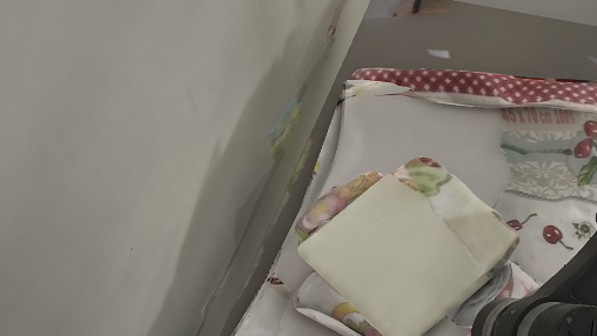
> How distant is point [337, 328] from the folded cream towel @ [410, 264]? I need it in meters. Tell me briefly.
Approximately 0.098 m.
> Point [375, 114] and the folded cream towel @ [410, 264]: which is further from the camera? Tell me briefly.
My answer is point [375, 114].
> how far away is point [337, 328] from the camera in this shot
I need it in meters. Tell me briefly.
Looks like 0.910 m.
